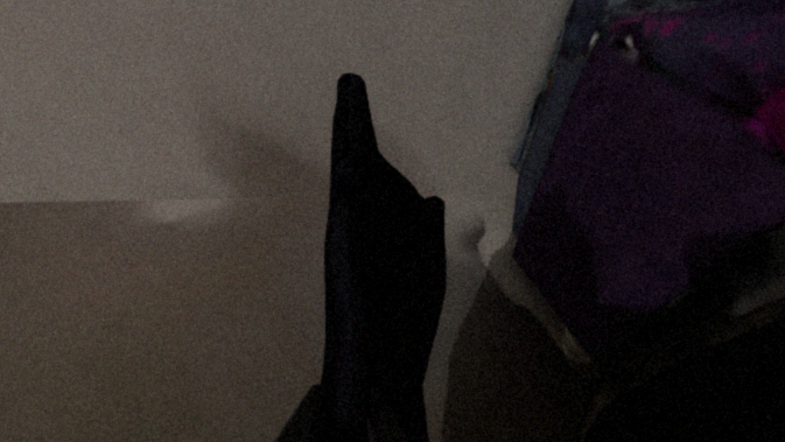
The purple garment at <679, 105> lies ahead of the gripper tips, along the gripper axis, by 0.163 metres.
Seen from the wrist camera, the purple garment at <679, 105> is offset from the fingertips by 0.212 metres right.
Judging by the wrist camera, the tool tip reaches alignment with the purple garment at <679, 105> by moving up.
